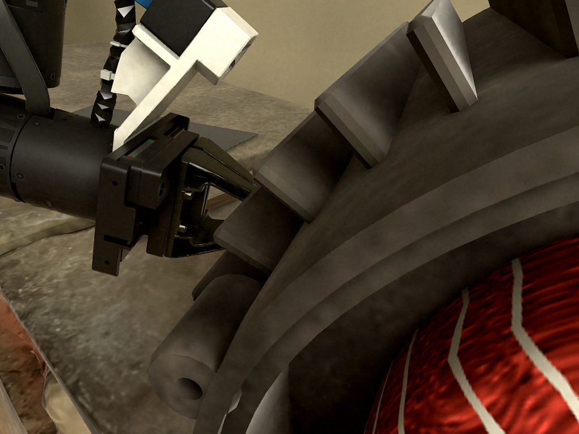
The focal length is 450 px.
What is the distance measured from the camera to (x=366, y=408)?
13.2 cm

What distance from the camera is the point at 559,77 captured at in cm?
6.1

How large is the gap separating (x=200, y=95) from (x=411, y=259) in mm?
922

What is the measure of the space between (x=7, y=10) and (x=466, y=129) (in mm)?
223

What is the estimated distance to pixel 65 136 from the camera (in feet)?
0.773

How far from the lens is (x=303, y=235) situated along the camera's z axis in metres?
0.088

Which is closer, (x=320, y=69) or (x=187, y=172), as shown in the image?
(x=187, y=172)

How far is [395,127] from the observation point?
9.8 cm

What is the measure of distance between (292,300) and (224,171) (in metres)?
0.183

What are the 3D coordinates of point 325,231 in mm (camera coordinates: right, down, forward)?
(6, 2, 73)

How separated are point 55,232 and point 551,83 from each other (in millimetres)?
515

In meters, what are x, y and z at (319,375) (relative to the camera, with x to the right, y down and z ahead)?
(0.009, 0.046, 0.132)

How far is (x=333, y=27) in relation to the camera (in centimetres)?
77.7

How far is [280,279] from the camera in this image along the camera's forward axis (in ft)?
0.250

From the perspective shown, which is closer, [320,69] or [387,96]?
[387,96]

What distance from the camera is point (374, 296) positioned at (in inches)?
4.47

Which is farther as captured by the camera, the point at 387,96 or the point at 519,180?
the point at 387,96

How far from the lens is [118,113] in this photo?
791 mm

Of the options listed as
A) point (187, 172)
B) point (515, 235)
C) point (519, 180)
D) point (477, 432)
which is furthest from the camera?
point (187, 172)

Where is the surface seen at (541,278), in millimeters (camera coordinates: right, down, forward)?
(48, 12, 85)

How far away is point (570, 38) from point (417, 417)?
69 millimetres

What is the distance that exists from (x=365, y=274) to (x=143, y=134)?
205 mm

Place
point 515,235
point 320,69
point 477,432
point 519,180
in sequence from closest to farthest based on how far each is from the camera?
point 519,180 < point 477,432 < point 515,235 < point 320,69
